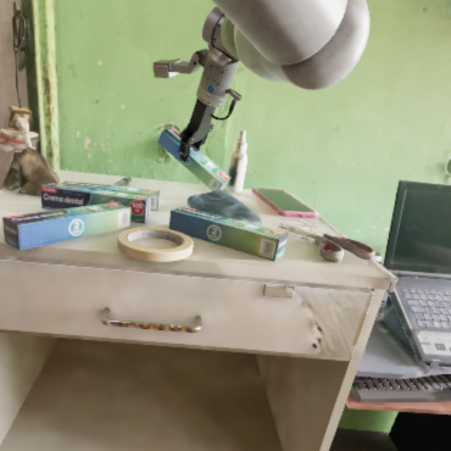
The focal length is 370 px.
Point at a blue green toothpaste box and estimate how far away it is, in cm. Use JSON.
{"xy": [31, 235], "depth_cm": 46.8}
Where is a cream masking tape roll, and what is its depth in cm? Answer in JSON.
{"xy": [128, 248], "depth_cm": 47.7}
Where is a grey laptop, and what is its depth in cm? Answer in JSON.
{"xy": [450, 238], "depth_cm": 92.9}
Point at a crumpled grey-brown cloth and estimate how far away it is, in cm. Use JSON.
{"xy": [35, 174], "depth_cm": 71.7}
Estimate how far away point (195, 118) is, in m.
0.748
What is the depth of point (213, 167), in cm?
82.6
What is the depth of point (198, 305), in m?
0.515
